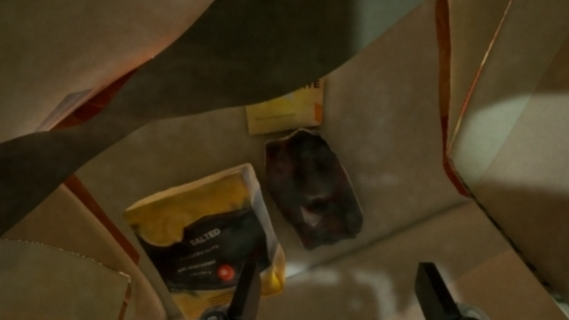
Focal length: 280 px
How far from the camera would you say the dark packet at x=319, y=206 is, in metres? No need to be exact.
Answer: 0.37 metres.
How far forward along the approach axis does the surface at x=210, y=230 sit relative to the gripper's fingertips, in metres? No need to be exact.
Answer: 0.12 metres.
my fingertips and the surface at x=463, y=138: how far apart, in metres? No need to be exact.
Answer: 0.16 metres.
